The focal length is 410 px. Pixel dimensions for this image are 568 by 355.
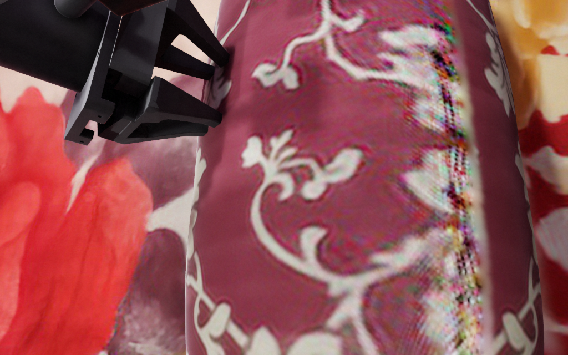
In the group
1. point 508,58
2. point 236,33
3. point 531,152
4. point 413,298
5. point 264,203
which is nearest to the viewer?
point 413,298

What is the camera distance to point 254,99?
248 mm

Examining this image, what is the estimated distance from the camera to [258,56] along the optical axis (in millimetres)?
257

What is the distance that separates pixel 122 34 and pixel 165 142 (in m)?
0.23

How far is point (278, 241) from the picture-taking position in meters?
0.21

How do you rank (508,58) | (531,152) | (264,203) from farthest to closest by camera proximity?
(508,58)
(531,152)
(264,203)

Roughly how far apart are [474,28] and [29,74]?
26.3 centimetres

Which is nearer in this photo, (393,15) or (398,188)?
(398,188)

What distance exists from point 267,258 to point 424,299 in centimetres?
7.6

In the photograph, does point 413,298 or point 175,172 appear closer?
point 413,298

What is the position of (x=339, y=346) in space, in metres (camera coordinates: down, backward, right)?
(0.075, -0.181, 0.025)

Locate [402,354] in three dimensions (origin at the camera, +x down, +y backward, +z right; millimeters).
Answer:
(77, -178, 52)

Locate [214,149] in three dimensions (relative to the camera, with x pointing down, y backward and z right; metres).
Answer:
(-0.018, -0.264, -0.045)

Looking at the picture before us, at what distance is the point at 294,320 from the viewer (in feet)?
0.62

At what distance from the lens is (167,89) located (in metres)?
0.23

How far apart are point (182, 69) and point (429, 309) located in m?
0.22

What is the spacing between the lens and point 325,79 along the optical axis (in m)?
0.23

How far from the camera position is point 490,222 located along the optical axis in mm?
209

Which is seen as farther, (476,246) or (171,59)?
(171,59)

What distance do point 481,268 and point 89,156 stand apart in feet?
1.30

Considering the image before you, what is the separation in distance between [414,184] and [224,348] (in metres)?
0.13

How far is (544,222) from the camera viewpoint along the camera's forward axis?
38.3 cm

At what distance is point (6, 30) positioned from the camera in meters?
0.20
